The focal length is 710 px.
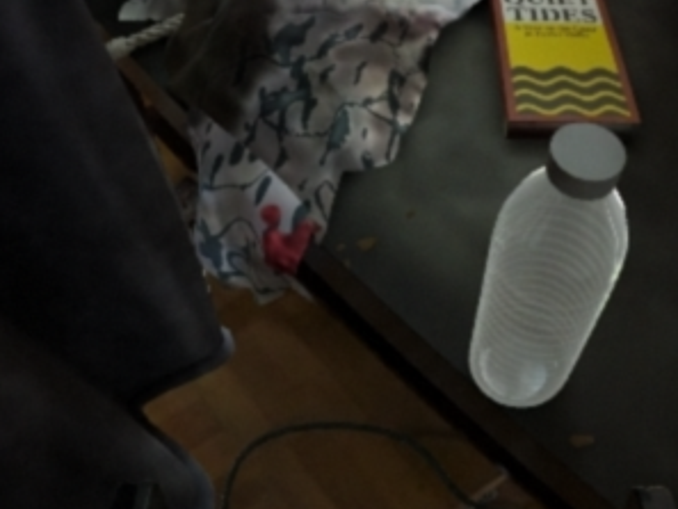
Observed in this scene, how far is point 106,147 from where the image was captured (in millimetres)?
155

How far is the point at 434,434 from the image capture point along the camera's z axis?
85.8 centimetres

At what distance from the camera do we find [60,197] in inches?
6.26

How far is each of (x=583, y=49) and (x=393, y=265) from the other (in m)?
0.255

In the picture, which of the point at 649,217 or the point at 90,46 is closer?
the point at 90,46

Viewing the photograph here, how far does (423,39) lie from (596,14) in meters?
0.160

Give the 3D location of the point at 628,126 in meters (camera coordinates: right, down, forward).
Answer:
(0.221, -0.095, 0.500)

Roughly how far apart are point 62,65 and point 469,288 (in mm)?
353

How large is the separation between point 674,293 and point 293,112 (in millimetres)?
302

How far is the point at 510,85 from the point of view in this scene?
0.524m

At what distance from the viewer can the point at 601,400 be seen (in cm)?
40.1

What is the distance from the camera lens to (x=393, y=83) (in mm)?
532

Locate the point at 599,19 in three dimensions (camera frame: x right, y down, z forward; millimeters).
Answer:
(228, -205, 564)

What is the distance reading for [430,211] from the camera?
19.19 inches

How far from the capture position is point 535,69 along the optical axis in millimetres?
532
